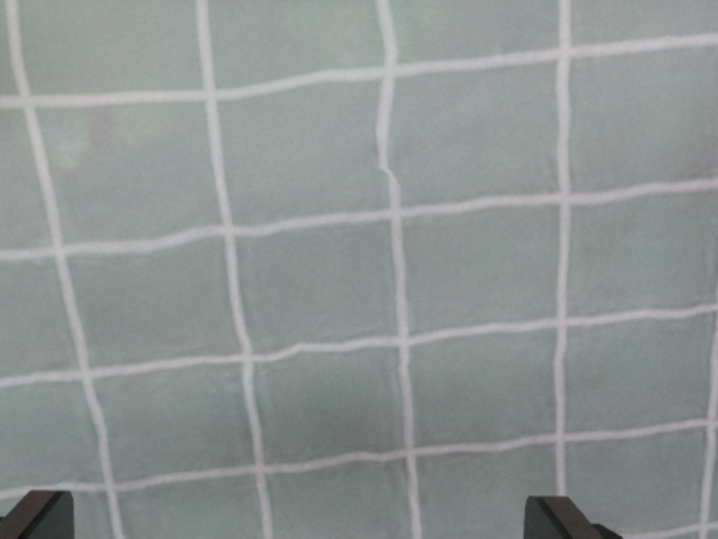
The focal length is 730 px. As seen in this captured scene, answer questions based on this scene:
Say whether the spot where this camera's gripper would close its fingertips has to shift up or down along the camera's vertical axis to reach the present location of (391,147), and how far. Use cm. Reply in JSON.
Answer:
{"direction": "up", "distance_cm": 8.5}

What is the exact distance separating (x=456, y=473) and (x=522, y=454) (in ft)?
0.071

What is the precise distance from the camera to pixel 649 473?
0.243 metres

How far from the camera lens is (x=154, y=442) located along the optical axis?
222mm

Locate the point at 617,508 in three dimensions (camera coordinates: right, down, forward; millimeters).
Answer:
(84, 78, 245)

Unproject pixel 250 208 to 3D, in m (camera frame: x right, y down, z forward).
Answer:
(-0.031, -0.017, 0.205)

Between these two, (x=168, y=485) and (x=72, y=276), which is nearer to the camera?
(x=72, y=276)

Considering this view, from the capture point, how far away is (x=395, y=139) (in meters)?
0.203

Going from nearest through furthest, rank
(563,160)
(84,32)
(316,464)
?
1. (84,32)
2. (563,160)
3. (316,464)

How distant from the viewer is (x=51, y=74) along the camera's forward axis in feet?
0.620

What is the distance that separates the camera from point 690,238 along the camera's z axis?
219mm

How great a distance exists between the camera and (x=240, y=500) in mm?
231

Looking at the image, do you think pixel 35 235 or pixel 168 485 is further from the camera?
pixel 168 485

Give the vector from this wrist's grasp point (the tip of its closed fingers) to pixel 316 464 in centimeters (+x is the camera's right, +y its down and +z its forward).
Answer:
(-0.2, 1.1, 8.6)

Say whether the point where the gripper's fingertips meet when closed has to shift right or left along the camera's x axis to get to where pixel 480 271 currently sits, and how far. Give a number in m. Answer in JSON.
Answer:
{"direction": "right", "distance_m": 0.047}

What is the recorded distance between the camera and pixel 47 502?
12.5 cm

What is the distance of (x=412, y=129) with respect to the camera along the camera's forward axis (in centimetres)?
20.2

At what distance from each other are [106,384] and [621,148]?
164 mm

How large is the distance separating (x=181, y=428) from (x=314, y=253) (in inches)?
2.71

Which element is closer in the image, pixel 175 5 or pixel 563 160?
pixel 175 5

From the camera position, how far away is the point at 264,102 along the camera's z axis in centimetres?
19.7

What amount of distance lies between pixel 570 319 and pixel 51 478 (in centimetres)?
16.7

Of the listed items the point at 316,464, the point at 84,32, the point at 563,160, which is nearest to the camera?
the point at 84,32

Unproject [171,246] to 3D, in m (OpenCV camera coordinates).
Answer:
(-0.053, -0.007, 0.205)

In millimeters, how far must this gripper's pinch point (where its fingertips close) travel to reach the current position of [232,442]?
86

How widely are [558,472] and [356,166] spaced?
119 millimetres

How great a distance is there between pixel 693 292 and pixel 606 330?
2.7 cm
